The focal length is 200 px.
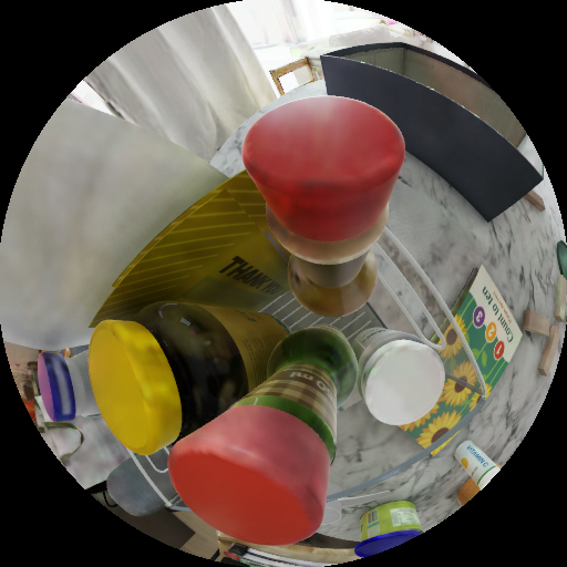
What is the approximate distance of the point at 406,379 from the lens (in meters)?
0.08

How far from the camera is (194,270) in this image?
86 mm

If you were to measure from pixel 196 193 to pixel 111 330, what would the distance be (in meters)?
0.06

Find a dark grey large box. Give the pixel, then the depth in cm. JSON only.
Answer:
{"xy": [428, 127], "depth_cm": 13.5}

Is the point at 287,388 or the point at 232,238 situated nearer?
the point at 287,388

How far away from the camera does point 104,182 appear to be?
1.30 inches

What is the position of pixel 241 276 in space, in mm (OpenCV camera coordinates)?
(-25, -4, 118)

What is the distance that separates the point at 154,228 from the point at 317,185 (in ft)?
0.26

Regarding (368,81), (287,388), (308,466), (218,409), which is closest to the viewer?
(308,466)

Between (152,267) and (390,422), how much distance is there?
0.439ft

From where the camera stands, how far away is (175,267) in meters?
0.08

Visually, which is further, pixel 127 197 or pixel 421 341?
pixel 421 341

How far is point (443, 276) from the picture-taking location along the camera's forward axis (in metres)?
0.17

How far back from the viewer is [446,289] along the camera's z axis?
0.16 meters

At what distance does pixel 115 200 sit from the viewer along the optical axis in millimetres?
43

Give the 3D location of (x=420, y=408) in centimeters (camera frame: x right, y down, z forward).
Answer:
(7.1, 6.5, 7.1)

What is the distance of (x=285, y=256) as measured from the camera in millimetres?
130

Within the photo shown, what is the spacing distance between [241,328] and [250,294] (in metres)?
0.06
